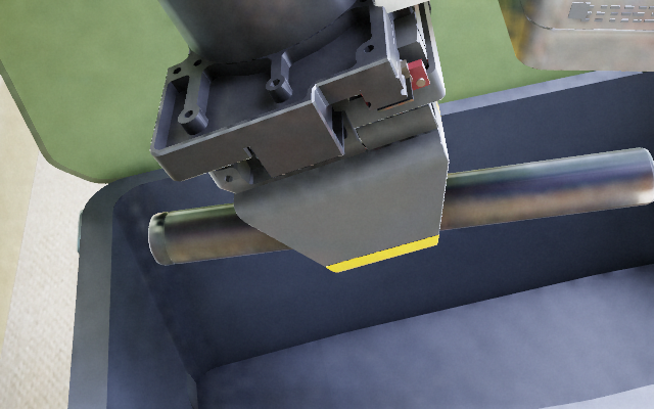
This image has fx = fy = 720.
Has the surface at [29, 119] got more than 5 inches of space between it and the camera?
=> yes
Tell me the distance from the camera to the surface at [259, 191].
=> roughly 7.8 inches
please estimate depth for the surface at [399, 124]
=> roughly 7.1 inches
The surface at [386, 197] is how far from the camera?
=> roughly 7.6 inches
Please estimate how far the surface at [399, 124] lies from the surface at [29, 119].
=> roughly 8.0 inches
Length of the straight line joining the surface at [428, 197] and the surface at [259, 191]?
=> roughly 1.8 inches
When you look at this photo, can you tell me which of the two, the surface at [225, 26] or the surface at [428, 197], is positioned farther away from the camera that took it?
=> the surface at [428, 197]
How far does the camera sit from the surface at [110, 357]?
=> roughly 10.9 inches
